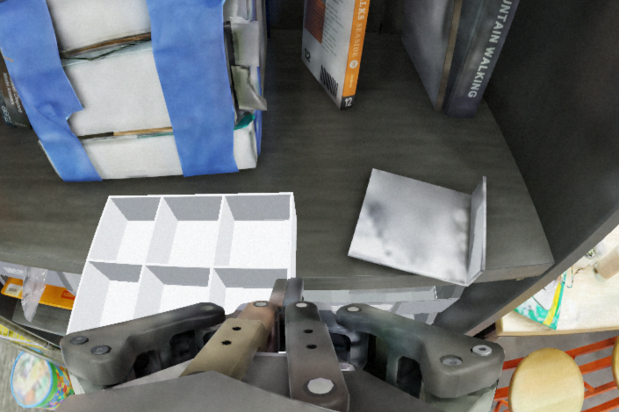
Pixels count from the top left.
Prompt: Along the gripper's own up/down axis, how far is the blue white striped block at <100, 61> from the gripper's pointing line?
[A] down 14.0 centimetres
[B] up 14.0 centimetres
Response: [B] up 14.0 centimetres

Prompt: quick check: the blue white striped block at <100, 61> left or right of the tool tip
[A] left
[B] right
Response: [A] left

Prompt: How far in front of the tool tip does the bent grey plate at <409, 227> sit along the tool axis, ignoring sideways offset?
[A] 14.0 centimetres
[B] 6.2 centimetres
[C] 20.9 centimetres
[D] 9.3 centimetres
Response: [D] 9.3 centimetres

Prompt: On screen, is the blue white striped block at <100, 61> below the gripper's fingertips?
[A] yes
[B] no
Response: [B] no

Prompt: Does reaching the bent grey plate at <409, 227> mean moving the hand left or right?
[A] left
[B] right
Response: [B] right

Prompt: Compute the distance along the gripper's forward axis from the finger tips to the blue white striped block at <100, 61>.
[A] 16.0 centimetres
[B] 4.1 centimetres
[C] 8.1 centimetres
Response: [B] 4.1 centimetres

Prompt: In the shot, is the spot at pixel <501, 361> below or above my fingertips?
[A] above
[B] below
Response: [B] below

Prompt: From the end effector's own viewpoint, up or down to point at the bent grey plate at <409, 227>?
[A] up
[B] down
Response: [A] up

